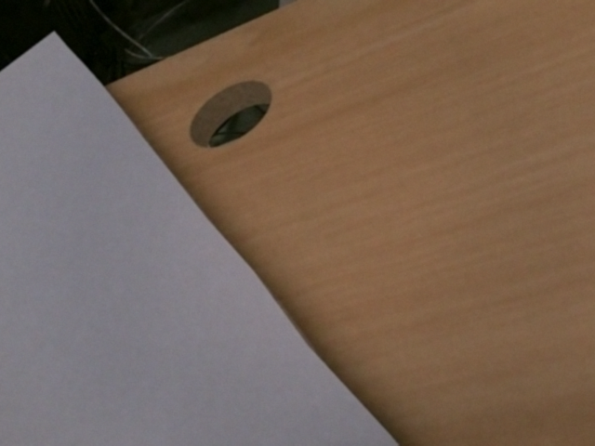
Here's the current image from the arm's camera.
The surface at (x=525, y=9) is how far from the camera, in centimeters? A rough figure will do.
28 centimeters
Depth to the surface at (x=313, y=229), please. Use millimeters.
255 millimeters
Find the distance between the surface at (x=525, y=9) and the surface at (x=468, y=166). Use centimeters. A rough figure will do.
10 centimeters
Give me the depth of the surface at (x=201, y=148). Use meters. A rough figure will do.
0.33 meters
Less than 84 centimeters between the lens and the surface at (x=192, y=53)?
yes
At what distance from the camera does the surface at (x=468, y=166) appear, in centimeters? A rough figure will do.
24 centimeters
